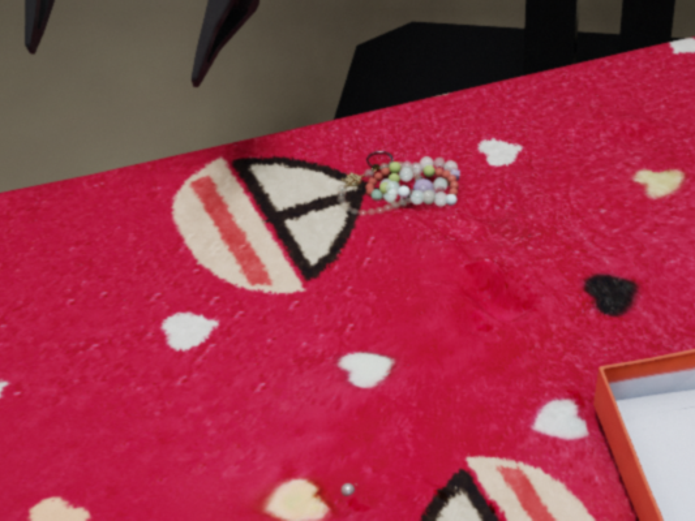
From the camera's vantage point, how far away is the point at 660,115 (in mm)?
1082

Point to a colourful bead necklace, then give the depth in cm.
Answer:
[425, 190], 101.8 cm

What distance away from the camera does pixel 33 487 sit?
847 millimetres

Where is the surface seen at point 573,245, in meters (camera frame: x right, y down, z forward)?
(0.144, -0.010, 0.982)

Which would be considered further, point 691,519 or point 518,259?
point 518,259

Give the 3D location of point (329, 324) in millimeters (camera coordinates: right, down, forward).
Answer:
(-11, 39, 938)

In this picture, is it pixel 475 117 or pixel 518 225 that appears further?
pixel 475 117

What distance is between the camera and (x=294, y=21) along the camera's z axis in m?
2.43

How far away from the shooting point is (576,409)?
2.909 ft

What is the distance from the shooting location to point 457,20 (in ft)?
7.92

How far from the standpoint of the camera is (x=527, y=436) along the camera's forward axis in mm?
873

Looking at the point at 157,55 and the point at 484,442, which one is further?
the point at 157,55

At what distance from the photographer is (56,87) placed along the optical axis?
7.639 ft

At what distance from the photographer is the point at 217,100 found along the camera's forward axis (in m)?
2.29

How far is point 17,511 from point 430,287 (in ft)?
0.94

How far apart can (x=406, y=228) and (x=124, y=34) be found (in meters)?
1.52

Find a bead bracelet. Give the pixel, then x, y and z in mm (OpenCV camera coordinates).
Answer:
(356,179), at (6, -55, 1040)

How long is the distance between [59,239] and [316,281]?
0.18 metres

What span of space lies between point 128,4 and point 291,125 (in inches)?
17.21
